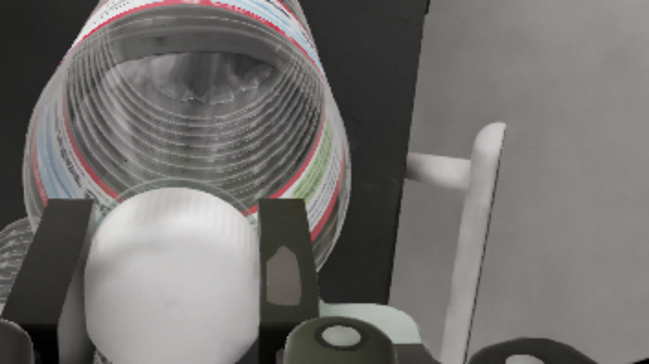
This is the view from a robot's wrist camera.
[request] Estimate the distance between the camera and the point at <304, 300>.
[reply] ~10.9 cm
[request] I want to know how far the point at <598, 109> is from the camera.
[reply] ~58.1 cm
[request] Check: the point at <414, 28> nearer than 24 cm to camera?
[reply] no
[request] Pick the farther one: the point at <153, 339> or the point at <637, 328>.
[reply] the point at <637, 328>
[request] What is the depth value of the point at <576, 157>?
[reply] ~59.3 cm
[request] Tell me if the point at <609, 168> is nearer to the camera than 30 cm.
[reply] no
